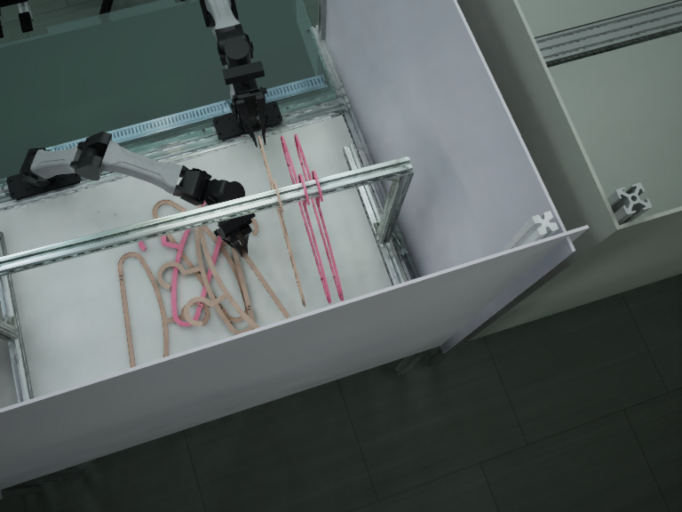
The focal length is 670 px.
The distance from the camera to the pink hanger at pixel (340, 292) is 150 centimeters.
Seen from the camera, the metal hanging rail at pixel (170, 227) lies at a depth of 138 centimeters.
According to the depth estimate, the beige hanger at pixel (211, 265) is 179 centimeters from the camera.
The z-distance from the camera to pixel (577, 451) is 252 centimeters.
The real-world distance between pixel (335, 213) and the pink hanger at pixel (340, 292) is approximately 49 centimeters.
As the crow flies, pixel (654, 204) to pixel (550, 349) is 83 centimeters.
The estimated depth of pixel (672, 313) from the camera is 269 centimeters.
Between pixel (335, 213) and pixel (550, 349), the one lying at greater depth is pixel (550, 349).
